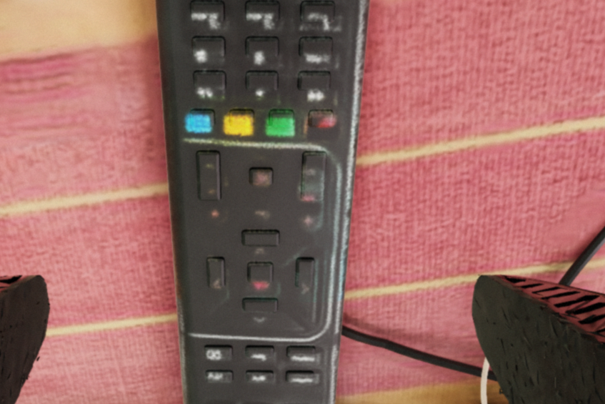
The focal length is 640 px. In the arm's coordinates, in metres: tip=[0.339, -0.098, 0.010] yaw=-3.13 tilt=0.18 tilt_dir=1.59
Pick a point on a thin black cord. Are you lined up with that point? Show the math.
Thin black cord: at (601, 241)
Going straight down, the gripper lands at: (258, 184)
Gap right in the image ~ 0.094 m
Gap up in the image ~ -0.021 m
Image right, in the arm's axes = (cos(yaw), sin(yaw)) = (cos(-3.13), sin(-3.13)) = (-1.000, -0.012)
Image up, in the arm's axes = (-sin(yaw), cos(yaw)) = (0.012, -1.000)
Move = gap right * image right + gap up * image up = 0.094 * (-1.000, -0.012) + (-0.021) * (0.012, -1.000) = (-0.094, 0.020) m
Goal = tip + move = (0.339, -0.098) + (-0.094, 0.020) = (0.245, -0.078) m
Length of the move = sqrt((-0.094)**2 + 0.020**2) = 0.096 m
Lined up (within 0.02 m)? 0.096 >= 0.02, so no
